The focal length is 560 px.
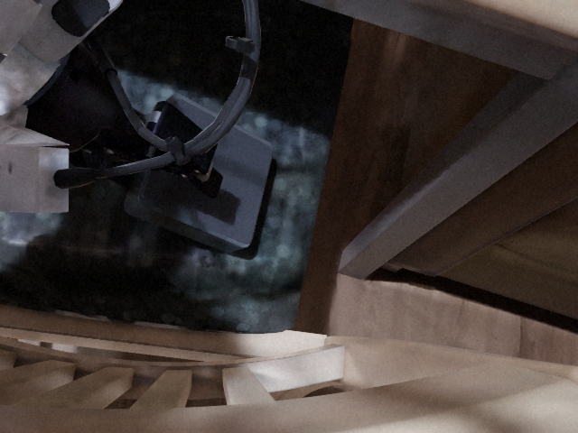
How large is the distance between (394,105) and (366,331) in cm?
50.1

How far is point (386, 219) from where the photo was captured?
32.83 inches

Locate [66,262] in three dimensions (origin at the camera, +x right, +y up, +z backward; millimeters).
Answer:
(-213, -44, -534)

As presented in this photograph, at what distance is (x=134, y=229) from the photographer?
555 mm

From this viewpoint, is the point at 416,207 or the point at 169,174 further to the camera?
the point at 416,207

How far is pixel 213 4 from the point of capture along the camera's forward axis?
66.0 centimetres

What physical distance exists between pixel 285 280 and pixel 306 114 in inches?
7.66

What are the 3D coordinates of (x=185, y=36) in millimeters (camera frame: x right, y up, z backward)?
(-118, 206, -639)

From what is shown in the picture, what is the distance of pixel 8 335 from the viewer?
57.8 cm

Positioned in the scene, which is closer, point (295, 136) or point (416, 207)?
point (295, 136)

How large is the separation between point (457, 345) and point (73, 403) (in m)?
0.939

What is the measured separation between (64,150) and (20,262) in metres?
0.263

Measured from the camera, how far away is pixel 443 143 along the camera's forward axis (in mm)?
859

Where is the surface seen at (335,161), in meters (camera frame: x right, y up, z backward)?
(0.097, 0.114, -1.164)

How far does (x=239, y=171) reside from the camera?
0.541m

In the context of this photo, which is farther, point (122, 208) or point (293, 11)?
point (293, 11)

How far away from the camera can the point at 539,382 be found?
180 millimetres

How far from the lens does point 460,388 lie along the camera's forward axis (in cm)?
19.2

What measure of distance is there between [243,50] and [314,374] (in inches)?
11.82

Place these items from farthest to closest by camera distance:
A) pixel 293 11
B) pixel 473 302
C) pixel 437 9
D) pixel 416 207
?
pixel 473 302 → pixel 416 207 → pixel 293 11 → pixel 437 9

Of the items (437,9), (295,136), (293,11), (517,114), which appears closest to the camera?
(437,9)

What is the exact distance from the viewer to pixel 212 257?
558 millimetres

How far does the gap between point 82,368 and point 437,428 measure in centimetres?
34.9
